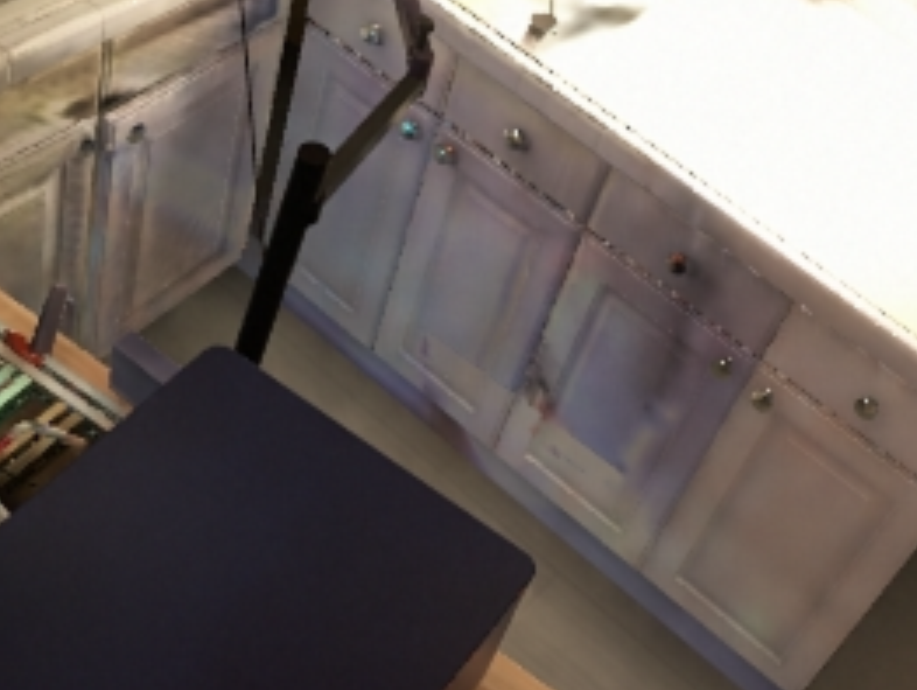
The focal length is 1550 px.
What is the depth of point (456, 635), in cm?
144.7
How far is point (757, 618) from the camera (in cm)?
257.4
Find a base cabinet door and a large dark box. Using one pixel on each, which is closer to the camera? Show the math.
Base cabinet door: pixel (789, 586), depth ≈ 249.1 cm
Large dark box: pixel (222, 590), depth ≈ 141.7 cm
Depths: 141.7 < 249.1
Closer to the camera: large dark box
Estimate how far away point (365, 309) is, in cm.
284.5
